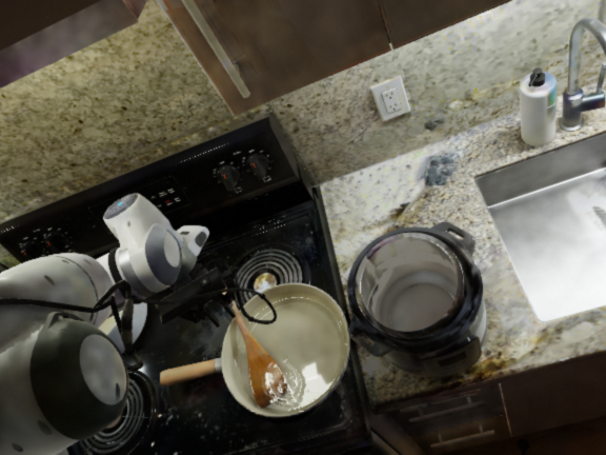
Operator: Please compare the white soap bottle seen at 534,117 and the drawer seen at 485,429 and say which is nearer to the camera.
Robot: white soap bottle
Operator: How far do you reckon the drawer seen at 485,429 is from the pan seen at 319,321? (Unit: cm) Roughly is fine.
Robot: 71
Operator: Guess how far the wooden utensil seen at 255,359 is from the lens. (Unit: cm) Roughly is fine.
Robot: 117
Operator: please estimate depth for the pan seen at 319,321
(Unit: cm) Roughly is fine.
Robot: 118
